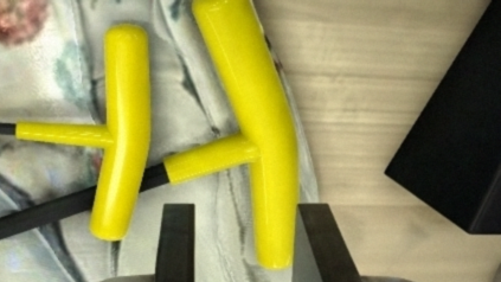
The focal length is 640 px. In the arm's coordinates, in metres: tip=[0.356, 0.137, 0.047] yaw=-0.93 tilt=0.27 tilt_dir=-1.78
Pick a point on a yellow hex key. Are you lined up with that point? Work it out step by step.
Yellow hex key: pixel (262, 114)
Where the gripper would land: (175, 63)
Gap right in the image ≈ 0.030 m
Gap up in the image ≈ -0.018 m
Image right, in the arm's axes = (cos(yaw), sin(yaw)) = (cos(-0.93), sin(-0.93)) = (0.598, -0.802)
Image up, in the arm's axes = (-sin(yaw), cos(yaw)) = (0.802, 0.598)
Move = gap right × image right + gap up × image up = 0.030 × (0.598, -0.802) + (-0.018) × (0.802, 0.598) = (0.004, -0.035) m
New position = tip + move = (0.356, 0.137) + (0.004, -0.035) = (0.360, 0.102) m
Distance to move = √(0.004² + (-0.035)²) = 0.035 m
Lined up (within 0.02 m)? 0.035 ≥ 0.02, so no
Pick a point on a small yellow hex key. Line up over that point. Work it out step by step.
Small yellow hex key: pixel (128, 159)
Where the gripper would land: (175, 63)
Gap right in the image ≈ -0.020 m
Gap up in the image ≈ -0.028 m
Image right, in the arm's axes = (cos(yaw), sin(yaw)) = (cos(-0.93), sin(-0.93)) = (0.598, -0.802)
Image up, in the arm's axes = (-sin(yaw), cos(yaw)) = (0.802, 0.598)
Move = gap right × image right + gap up × image up = -0.020 × (0.598, -0.802) + (-0.028) × (0.802, 0.598) = (-0.034, -0.001) m
New position = tip + move = (0.356, 0.137) + (-0.034, -0.001) = (0.322, 0.136) m
Distance to move = √((-0.034)² + (-0.001)²) = 0.034 m
Already lined up (within 0.02 m)? 0.034 ≥ 0.02, so no
